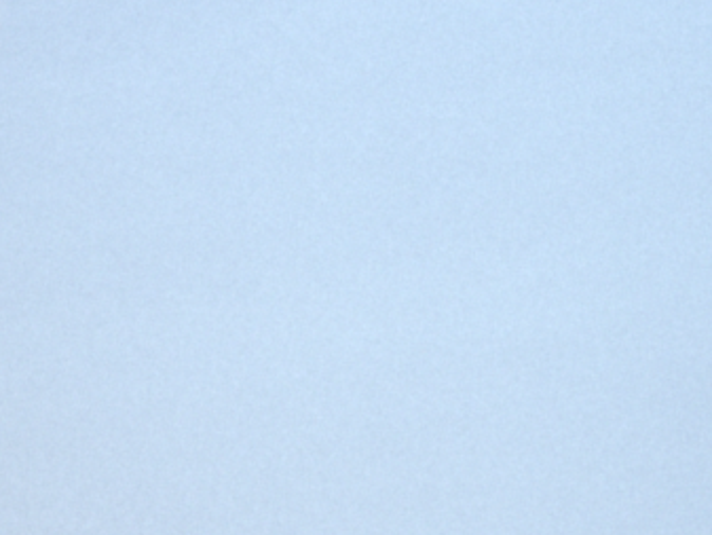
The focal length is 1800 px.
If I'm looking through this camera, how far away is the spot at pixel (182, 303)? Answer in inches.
4.2 inches

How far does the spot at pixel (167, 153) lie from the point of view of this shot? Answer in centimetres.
11.5 centimetres

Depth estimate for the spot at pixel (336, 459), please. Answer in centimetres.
10.1 centimetres

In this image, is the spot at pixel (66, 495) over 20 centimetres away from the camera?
Nope

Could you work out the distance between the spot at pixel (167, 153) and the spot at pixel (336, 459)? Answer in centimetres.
2.6 centimetres

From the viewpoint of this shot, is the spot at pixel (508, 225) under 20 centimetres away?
Yep

